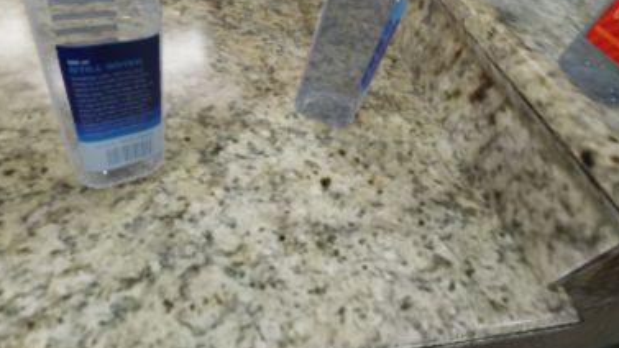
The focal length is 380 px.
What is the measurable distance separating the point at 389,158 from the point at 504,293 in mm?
141

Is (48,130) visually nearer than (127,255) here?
No

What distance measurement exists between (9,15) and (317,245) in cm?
36.5

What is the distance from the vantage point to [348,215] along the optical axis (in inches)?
12.10

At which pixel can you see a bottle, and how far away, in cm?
(371,10), 27.7 cm

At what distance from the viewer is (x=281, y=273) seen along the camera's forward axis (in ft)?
0.859

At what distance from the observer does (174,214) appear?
0.267 metres

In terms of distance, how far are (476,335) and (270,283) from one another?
0.485 feet

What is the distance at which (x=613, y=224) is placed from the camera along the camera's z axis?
0.862 feet

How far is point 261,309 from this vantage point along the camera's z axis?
243 mm

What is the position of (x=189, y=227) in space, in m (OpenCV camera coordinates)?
(-0.083, 0.036, 0.264)

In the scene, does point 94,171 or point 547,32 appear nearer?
point 94,171

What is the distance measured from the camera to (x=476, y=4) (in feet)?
1.187

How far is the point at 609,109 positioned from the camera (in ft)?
0.942

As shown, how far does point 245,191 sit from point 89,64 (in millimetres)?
143

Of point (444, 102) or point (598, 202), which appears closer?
point (598, 202)

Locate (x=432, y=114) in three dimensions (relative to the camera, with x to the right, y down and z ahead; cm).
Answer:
(13.7, -6.7, 42.8)

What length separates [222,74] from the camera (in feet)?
1.234
